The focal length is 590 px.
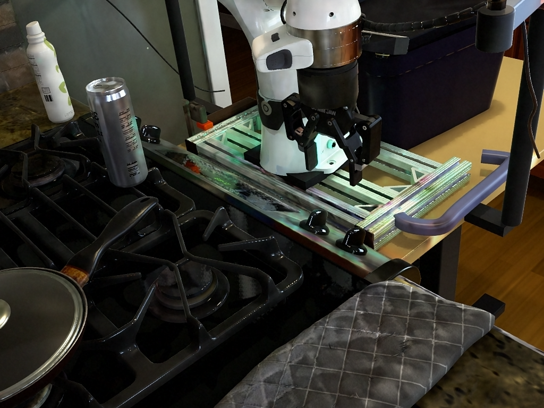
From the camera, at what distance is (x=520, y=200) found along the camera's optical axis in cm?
93.3

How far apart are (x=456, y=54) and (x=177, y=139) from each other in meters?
0.95

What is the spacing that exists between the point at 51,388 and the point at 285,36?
1.549ft

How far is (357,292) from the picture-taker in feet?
2.39

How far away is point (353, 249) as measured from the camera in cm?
81.3

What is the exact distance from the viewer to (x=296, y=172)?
106.9cm

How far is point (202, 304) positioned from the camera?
72.9 centimetres

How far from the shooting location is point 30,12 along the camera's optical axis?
140.0 centimetres

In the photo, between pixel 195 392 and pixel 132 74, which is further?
pixel 132 74

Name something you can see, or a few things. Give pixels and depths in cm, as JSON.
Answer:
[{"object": "white bottle", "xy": [49, 79], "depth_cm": 117.7}, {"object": "grate", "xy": [40, 198], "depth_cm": 89.9}, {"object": "stove knob", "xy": [319, 215], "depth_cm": 86.6}, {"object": "tall silver can", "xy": [116, 107], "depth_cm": 81.0}, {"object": "pan", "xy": [82, 274], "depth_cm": 66.1}]

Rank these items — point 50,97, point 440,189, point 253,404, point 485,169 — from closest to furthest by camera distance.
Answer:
point 253,404
point 440,189
point 485,169
point 50,97

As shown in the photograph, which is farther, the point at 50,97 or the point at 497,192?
the point at 50,97

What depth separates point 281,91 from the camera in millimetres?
999

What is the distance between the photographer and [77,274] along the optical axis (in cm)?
66.0

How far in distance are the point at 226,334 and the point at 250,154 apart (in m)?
0.54

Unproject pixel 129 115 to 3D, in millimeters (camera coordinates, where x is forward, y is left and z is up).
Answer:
(831, 199, 124)

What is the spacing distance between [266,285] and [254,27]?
467 mm

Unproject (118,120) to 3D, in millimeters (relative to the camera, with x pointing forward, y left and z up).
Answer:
(820, 212, 116)
